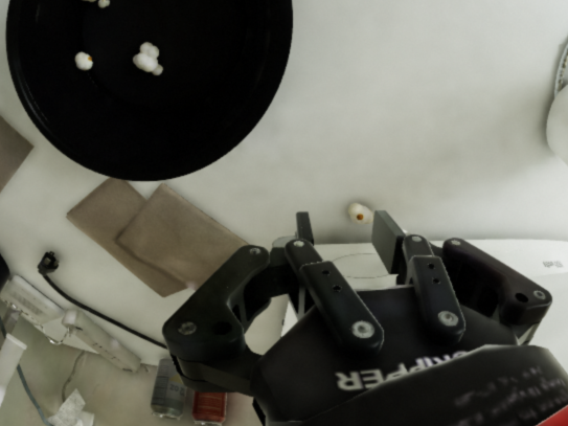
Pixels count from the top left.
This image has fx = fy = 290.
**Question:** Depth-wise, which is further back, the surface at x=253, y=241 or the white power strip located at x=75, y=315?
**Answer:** white power strip located at x=75, y=315

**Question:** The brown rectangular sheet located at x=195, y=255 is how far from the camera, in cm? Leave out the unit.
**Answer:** 29.1

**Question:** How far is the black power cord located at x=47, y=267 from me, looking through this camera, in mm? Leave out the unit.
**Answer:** 285

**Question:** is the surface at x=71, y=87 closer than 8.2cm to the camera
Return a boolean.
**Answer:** false

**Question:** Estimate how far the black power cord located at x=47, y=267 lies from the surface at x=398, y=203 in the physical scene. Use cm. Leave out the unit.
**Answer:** 42.5

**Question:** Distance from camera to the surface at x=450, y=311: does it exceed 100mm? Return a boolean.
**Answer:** false

